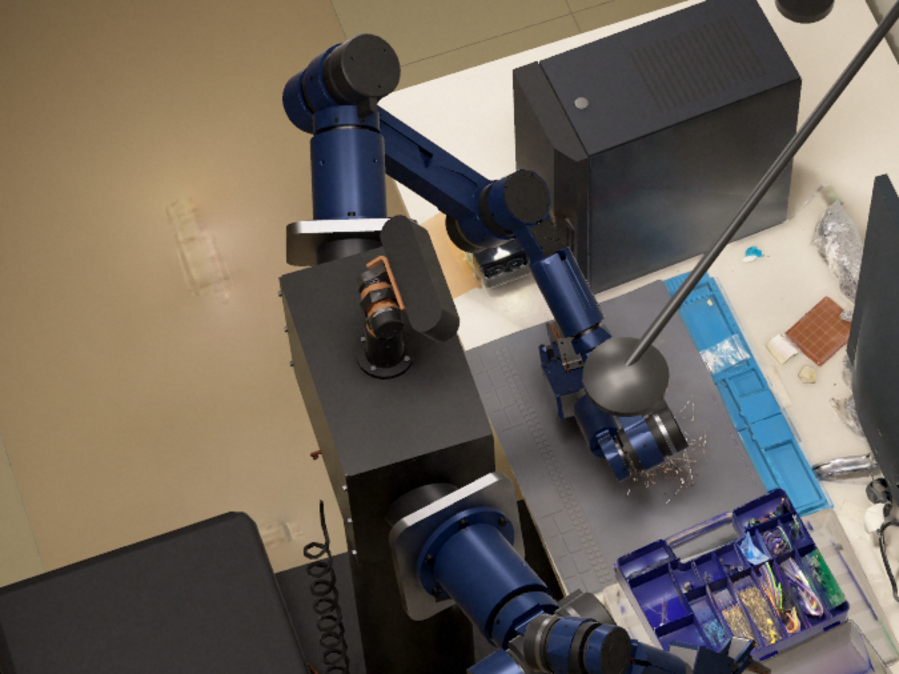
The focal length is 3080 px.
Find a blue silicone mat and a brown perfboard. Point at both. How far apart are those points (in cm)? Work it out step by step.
Blue silicone mat: at (707, 327), depth: about 431.9 cm
Brown perfboard: at (834, 332), depth: about 431.0 cm
Gap in the image plane: about 17.7 cm
Depth gap = 431.9 - 431.0 = 0.9 cm
Distance = sqrt(gap in the image plane^2 + depth gap^2) = sqrt(17.7^2 + 0.9^2) = 17.7 cm
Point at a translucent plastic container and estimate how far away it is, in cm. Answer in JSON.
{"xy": [822, 662], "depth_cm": 401.3}
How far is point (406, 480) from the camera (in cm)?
363.4
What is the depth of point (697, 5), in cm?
414.7
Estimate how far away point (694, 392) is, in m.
4.259
